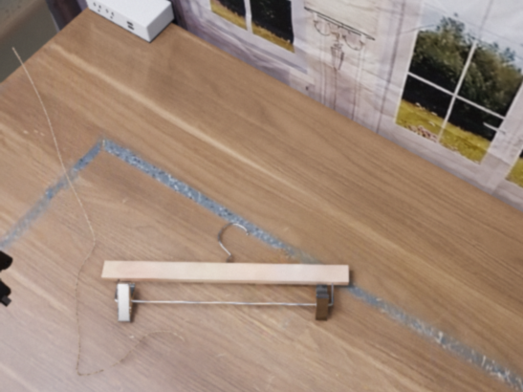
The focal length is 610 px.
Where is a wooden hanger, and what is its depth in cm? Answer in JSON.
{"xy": [326, 278], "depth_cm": 87.1}
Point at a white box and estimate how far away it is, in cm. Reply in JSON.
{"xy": [158, 10], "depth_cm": 106.0}
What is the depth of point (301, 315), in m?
0.86
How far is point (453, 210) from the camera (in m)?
0.95
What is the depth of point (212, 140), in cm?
99.2
